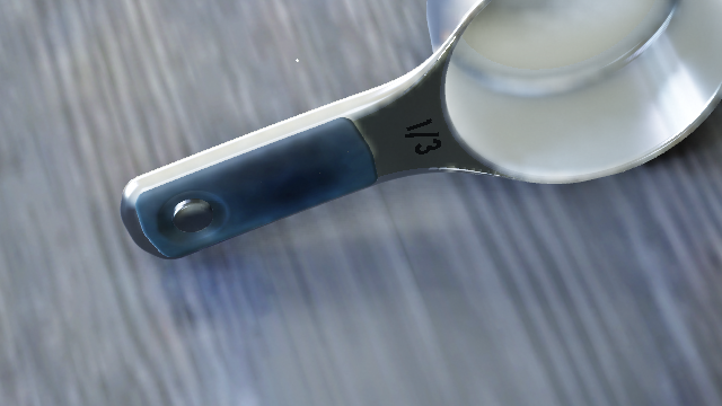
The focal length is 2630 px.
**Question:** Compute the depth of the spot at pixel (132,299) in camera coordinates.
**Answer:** 55.0 cm

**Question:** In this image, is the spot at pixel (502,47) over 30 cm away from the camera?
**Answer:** yes

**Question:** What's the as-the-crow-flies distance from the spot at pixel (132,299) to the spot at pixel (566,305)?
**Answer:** 9.1 cm

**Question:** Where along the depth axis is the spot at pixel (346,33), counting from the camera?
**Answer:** 59.0 cm

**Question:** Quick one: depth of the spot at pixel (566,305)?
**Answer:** 53.8 cm

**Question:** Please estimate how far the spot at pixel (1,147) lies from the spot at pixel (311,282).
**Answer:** 8.1 cm

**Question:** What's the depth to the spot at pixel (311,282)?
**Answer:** 54.8 cm

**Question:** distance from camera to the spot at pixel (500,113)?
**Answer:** 56.2 cm

